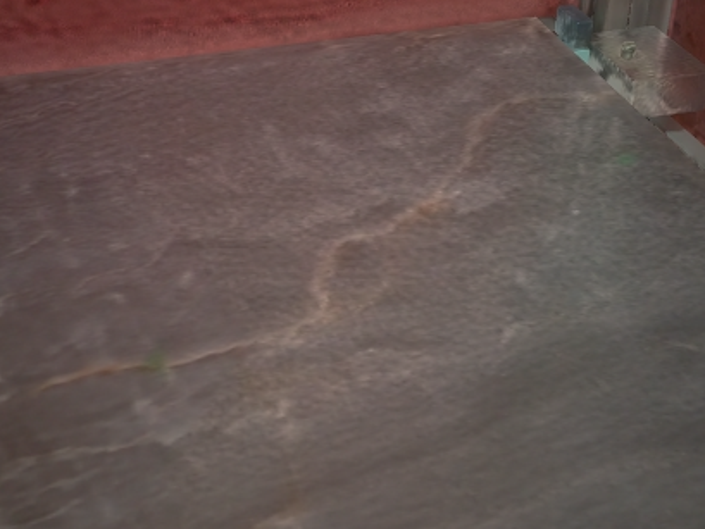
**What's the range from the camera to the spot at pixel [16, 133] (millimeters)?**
Looks like 405 mm.

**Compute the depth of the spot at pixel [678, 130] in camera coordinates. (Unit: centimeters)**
52.1 cm from the camera.

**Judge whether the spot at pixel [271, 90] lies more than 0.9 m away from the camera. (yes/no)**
no

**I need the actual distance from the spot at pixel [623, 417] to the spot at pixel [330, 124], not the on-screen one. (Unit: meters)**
About 0.169 m.

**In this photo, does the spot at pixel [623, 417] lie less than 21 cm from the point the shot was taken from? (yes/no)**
no

